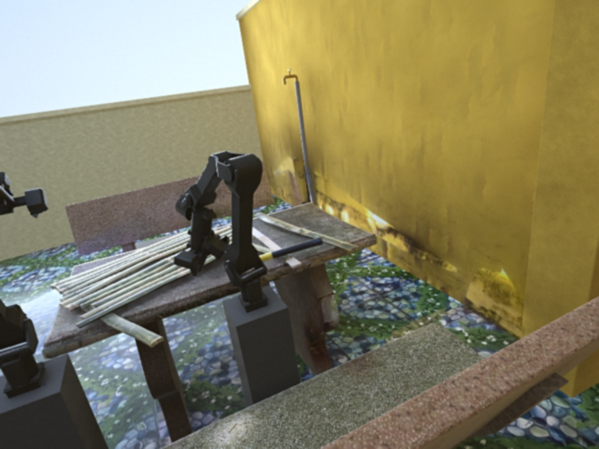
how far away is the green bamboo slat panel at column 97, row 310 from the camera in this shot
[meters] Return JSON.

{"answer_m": 1.01}

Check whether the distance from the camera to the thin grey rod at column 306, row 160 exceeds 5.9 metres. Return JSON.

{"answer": false}

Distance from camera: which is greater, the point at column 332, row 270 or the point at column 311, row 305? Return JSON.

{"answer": "point at column 332, row 270"}

